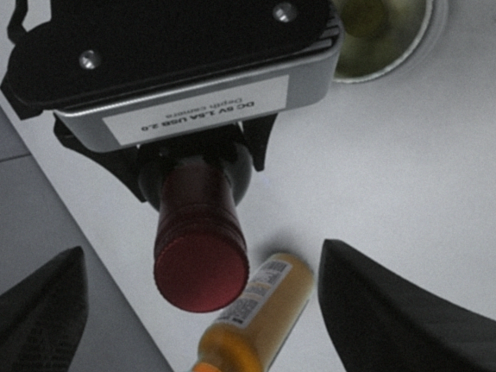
From the fingertips, the distance to the orange juice bottle at x=221, y=370 comes to 17.5 cm.
Taken left-right from the claw, the spot at pixel x=289, y=205 is located 8.9 cm right.
For the fingertips to be even with the spot at pixel x=289, y=205, the arm must advance 23.8 cm.
